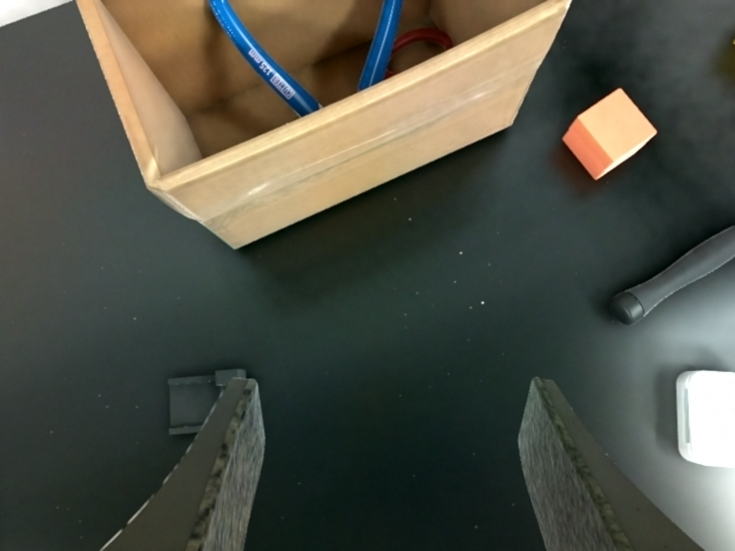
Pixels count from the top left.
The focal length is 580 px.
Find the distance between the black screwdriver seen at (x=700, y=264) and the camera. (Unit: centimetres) 34.5 centimetres
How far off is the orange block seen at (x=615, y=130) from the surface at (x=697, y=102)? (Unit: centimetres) 8.4 centimetres
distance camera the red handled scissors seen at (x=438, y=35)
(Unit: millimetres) 380 millimetres
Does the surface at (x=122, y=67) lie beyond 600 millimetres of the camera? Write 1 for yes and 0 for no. 0
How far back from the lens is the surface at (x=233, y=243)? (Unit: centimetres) 34.8 centimetres
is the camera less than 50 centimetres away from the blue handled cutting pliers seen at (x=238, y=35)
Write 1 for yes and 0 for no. 1
